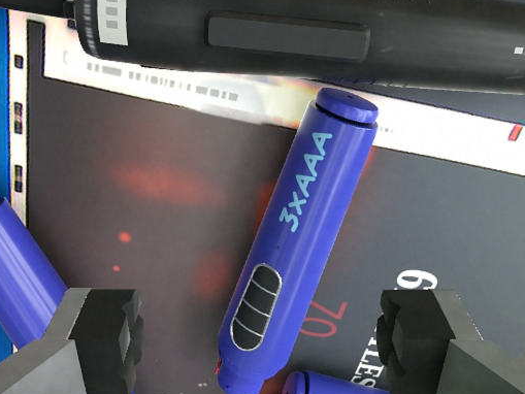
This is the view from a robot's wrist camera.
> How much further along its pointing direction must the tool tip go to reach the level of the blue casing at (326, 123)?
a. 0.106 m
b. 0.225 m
a
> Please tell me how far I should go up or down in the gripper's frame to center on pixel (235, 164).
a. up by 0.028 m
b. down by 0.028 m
b
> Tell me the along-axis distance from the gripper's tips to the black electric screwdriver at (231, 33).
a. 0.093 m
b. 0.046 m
a
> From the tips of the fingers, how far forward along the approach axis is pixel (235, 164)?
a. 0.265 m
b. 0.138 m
b
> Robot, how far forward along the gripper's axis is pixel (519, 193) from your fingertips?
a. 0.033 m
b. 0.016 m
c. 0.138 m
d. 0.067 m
c
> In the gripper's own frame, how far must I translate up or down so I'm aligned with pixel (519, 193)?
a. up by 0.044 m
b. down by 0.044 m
b
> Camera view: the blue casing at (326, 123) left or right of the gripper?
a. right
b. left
a
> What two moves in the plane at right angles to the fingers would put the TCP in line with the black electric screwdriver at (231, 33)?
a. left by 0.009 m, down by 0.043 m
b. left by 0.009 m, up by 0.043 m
b
